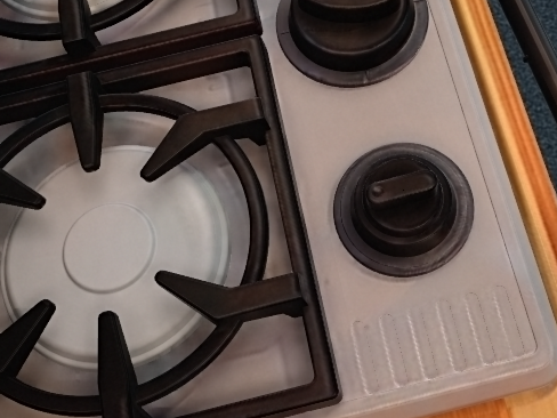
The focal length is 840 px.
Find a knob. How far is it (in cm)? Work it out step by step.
Position in the image: (369, 8)
Opposite edges: (289, 13), (415, 13)
Size in the image = 415 − 289 = 126 px
Actual size ≈ 4.9 cm
Distance from the camera = focal length × actual size ÷ size in the image = 840 × 4.9 ÷ 126 = 32.7 cm
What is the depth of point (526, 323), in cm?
28.6
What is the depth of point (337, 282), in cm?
29.6
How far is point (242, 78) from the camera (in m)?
0.330
